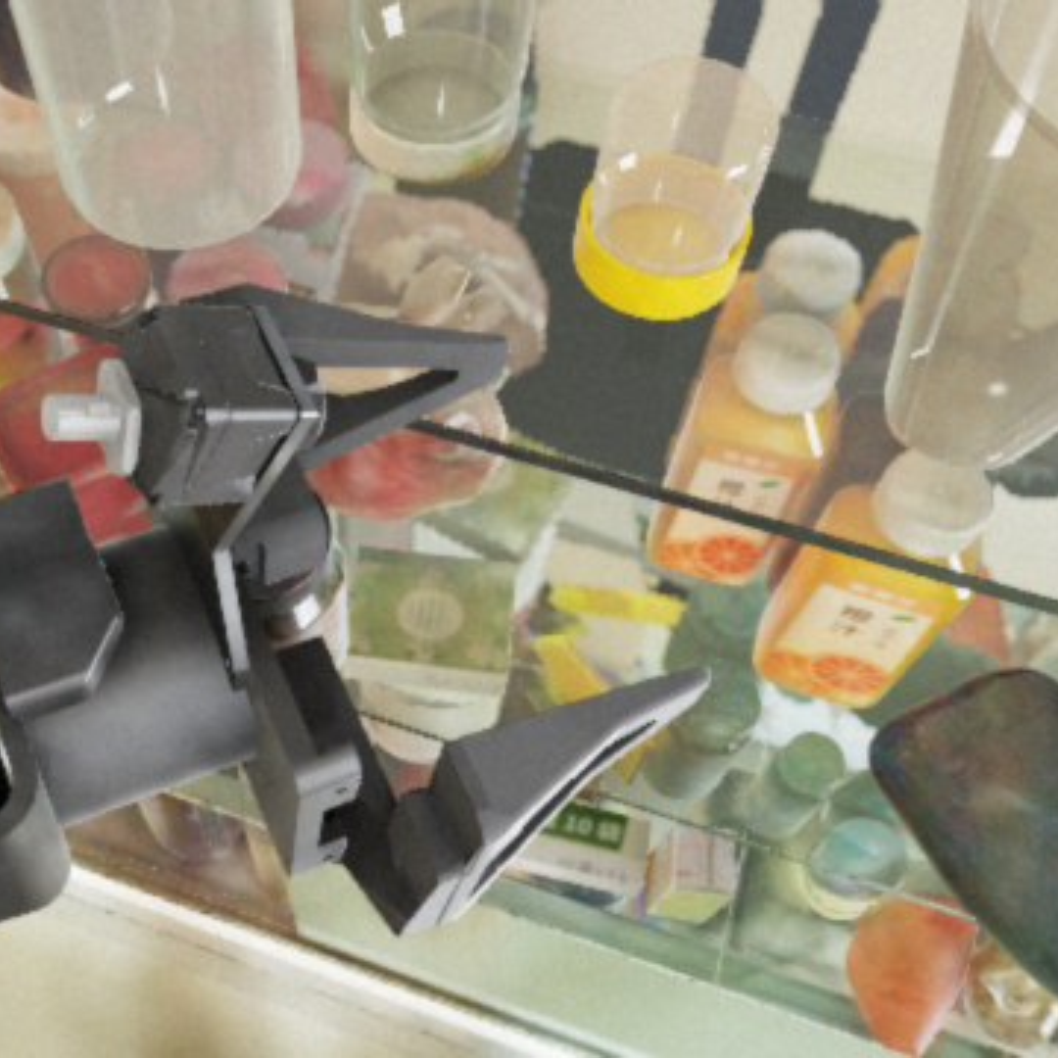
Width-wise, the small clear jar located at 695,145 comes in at 4.7 cm.
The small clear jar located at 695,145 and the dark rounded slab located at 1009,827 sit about 36.6 cm from each other.
